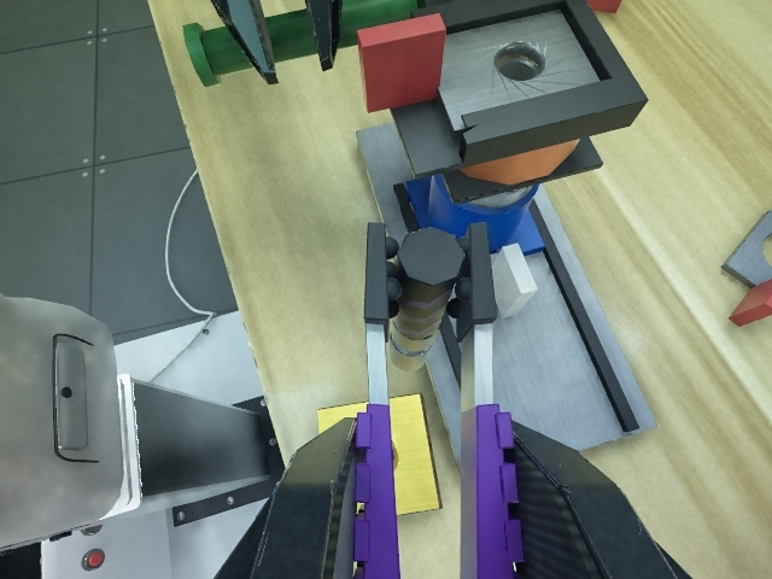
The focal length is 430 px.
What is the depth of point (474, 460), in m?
0.070
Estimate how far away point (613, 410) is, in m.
0.209
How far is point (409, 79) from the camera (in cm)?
13.8
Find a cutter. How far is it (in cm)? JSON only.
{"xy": [409, 341], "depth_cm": 10.5}
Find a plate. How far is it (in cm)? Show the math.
Location: (460, 85)
Edge pixels: (363, 94), (582, 48)
Size in pixels = sqrt((582 - 363)^2 + (94 - 48)^2) = 224 px
True size ≈ 7.7 cm
Distance from the camera = focal length * true size / size in pixels = 430 * 7.7 / 224 = 14.8 cm
